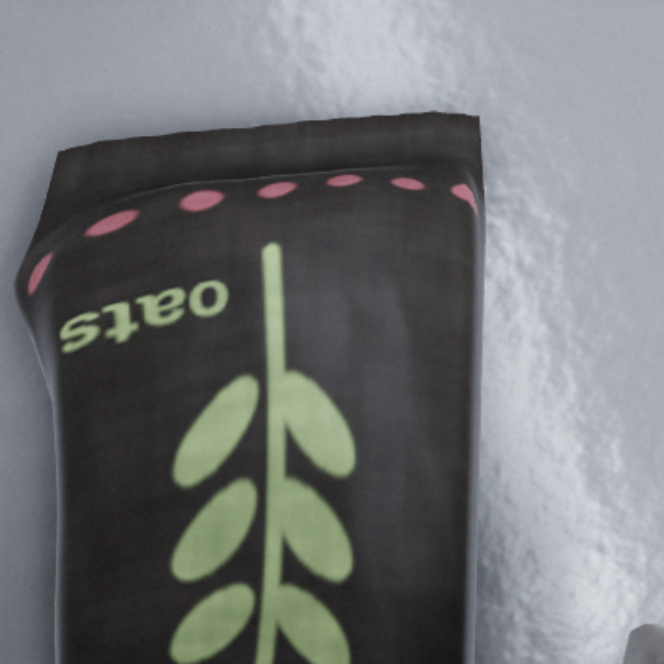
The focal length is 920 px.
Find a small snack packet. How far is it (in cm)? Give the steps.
Position in the image: (230, 303)
Edge pixels: (54, 440), (479, 440)
Size in pixels = 479 - 54 = 425 px
Actual size ≈ 5.4 cm
Depth = focal length * actual size / size in pixels = 920 * 5.4 / 425 = 11.7 cm
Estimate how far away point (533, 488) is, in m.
0.133
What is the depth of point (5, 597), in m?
0.134
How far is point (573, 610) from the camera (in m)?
0.135
